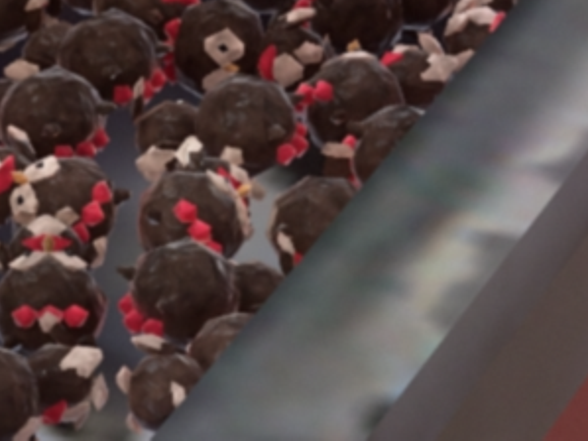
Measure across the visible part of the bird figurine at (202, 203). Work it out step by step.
Actual size ≈ 2.2 cm
Opposite edges: (147, 188), (249, 217)
Size in pixels = √((249 - 147)² + (217 - 188)²) = 106 px
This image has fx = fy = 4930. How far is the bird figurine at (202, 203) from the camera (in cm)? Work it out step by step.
Depth = focal length · actual size / size in pixels = 4930 · 2.2 / 106 = 102.3 cm
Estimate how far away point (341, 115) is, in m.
1.049
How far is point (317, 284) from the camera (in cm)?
79.9
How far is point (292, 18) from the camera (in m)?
1.073
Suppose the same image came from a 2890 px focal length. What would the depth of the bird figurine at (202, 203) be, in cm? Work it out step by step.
Depth = focal length · actual size / size in pixels = 2890 · 2.2 / 106 = 60.0 cm
